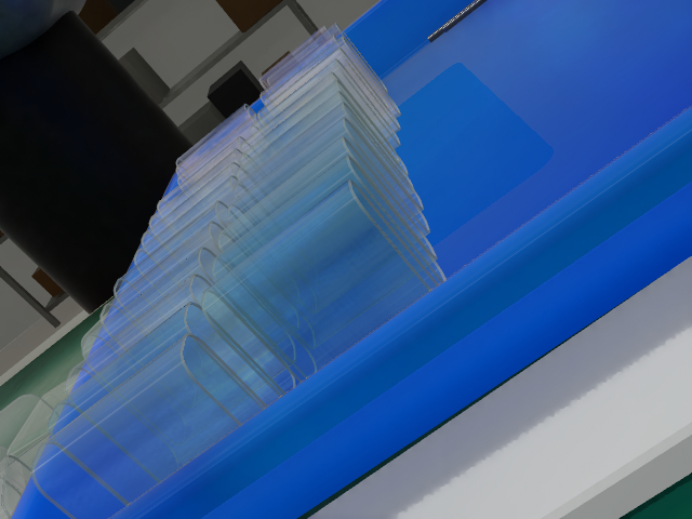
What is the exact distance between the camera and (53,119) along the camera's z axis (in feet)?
1.522

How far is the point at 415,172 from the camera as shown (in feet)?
0.925

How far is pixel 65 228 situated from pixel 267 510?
1.167 feet

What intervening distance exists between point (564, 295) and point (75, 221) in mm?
388

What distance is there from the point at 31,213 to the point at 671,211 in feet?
1.364

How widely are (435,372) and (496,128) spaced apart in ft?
0.430

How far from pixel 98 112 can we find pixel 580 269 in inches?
15.40

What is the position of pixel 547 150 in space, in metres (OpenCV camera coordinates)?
(0.056, -0.030, 0.225)

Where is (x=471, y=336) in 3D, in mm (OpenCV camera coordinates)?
(23, 14, 150)

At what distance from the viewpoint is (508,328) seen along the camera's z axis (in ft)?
0.498

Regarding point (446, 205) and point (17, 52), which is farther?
point (17, 52)

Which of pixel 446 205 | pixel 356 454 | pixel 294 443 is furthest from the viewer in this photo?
pixel 446 205

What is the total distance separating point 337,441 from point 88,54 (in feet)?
1.292

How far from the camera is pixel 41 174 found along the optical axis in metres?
0.468

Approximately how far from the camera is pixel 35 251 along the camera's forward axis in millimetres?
502

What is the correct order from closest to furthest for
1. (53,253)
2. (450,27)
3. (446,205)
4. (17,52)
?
1. (446,205)
2. (450,27)
3. (17,52)
4. (53,253)

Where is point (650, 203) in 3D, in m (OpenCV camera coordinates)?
(0.048, -0.009, 0.127)

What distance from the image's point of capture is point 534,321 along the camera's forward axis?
15.3 centimetres

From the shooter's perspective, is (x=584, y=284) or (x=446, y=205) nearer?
(x=584, y=284)

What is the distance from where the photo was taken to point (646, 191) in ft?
0.413

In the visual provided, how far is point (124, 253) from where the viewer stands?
491mm

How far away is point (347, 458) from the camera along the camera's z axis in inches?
6.48

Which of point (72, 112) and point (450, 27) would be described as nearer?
point (450, 27)
